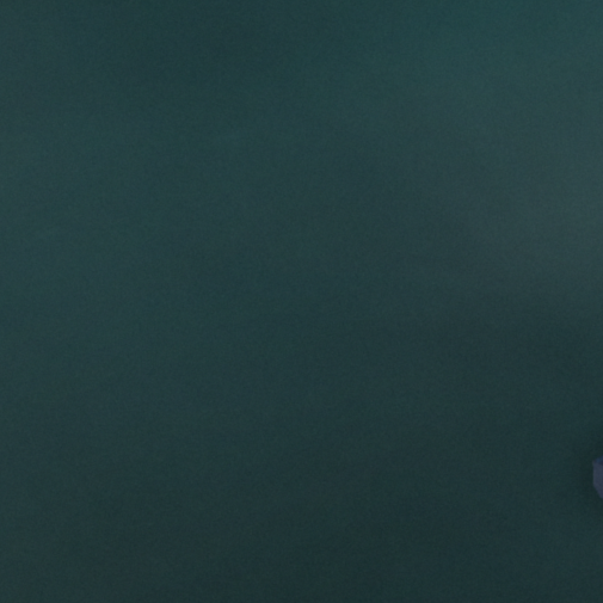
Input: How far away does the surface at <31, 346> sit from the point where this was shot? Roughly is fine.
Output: Along the camera's viewing axis, the surface at <31, 346> is 26 centimetres out.
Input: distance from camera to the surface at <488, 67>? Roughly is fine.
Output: Seen from the camera, the surface at <488, 67> lies at a depth of 26 centimetres.
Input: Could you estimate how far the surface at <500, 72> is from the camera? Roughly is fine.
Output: Along the camera's viewing axis, the surface at <500, 72> is 26 centimetres out.
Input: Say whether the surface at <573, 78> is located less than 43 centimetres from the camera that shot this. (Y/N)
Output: Y.
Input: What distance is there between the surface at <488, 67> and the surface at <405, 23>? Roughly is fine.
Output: From the surface at <488, 67> to the surface at <405, 23> it is 3 centimetres.
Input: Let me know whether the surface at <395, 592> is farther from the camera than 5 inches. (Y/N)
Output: Y.
